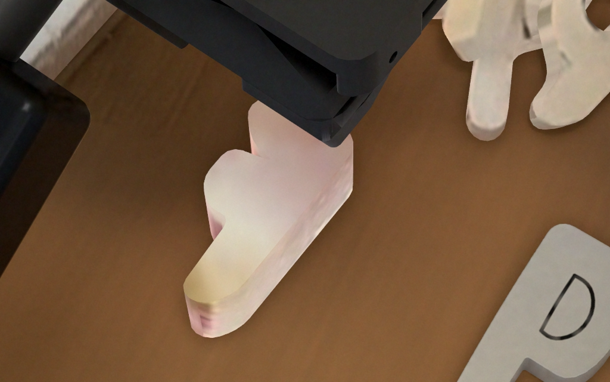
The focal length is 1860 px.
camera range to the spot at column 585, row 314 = 18.1 inches
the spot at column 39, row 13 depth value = 12.0 inches
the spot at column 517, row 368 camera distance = 17.9 inches
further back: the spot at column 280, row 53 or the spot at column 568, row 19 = the spot at column 568, row 19
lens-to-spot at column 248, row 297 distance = 18.1 inches
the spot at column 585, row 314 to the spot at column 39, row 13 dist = 7.9 inches
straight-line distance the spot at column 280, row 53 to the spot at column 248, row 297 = 5.3 inches
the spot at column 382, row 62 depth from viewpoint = 12.7 inches
